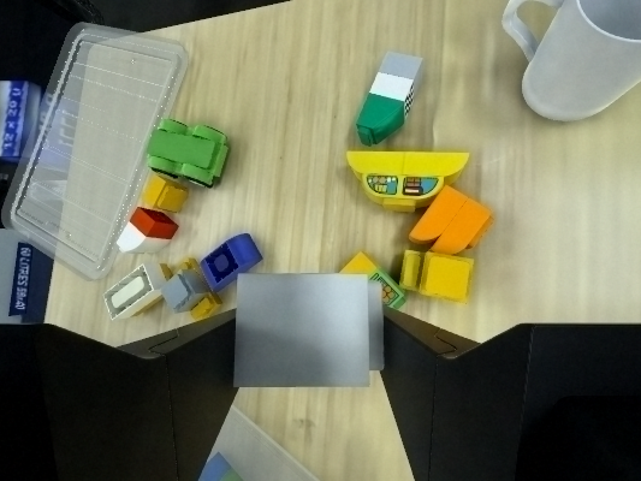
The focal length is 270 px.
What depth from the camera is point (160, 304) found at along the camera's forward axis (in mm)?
319

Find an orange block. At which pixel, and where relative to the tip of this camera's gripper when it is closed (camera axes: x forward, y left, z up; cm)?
(468,220), offset (9.1, -11.3, 4.5)

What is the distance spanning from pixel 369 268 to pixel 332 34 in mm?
250

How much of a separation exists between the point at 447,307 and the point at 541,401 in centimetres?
21.2

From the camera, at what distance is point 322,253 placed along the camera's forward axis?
0.863 feet

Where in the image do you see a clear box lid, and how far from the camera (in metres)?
[102,138], 0.374 metres

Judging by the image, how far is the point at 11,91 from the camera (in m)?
0.652

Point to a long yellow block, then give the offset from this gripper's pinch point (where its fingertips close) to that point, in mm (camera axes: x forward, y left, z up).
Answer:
(415, 173), offset (107, -79, 83)

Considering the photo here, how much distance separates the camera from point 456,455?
0.046m

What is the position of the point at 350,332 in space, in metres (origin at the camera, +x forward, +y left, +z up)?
(0.077, -0.009, -0.026)

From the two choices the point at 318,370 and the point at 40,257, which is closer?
the point at 318,370

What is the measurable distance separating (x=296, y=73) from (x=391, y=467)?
386mm

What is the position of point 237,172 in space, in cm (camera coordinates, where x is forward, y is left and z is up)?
(30.4, 9.1, 7.6)

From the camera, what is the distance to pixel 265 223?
28.7 centimetres

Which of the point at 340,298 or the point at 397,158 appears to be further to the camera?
the point at 397,158

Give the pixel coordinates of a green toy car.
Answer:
(180, 146)

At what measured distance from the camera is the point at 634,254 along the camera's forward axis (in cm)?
18.8

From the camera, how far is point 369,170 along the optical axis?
0.733 ft

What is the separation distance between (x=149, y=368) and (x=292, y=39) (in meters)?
0.349

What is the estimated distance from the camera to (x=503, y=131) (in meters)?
0.223

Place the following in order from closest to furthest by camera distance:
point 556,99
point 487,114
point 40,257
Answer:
point 556,99 < point 487,114 < point 40,257
